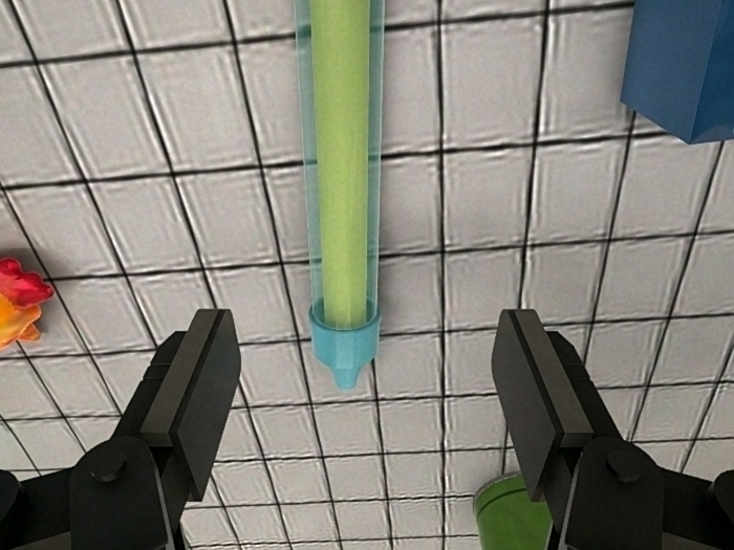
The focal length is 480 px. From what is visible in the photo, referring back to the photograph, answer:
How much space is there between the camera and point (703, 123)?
0.143 meters

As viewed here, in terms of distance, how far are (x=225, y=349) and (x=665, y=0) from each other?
17.2 cm

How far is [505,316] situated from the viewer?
0.111 meters

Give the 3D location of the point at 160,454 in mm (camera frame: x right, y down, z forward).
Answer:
(-36, 31, 83)

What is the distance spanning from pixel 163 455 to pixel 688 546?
3.38 inches

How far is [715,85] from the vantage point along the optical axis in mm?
137

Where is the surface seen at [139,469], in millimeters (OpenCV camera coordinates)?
(-36, 31, 75)

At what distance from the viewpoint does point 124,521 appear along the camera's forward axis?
0.068m

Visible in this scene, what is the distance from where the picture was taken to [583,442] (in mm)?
84

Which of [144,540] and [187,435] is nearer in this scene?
[144,540]

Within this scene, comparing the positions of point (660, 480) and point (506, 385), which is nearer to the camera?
point (660, 480)

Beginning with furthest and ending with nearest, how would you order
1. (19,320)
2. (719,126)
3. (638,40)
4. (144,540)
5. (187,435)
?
1. (19,320)
2. (638,40)
3. (719,126)
4. (187,435)
5. (144,540)

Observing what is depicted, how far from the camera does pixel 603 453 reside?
3.06 inches

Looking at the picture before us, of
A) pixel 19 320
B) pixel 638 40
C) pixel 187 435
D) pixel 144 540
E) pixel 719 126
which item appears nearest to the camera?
pixel 144 540

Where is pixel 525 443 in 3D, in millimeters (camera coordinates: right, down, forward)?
(33, 35, 97)

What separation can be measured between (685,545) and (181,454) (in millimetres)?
83

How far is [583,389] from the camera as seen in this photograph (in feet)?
0.313

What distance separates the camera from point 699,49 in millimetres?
138

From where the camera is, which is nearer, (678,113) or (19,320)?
(678,113)

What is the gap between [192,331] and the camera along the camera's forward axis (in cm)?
10.4

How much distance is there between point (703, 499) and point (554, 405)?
0.083 ft
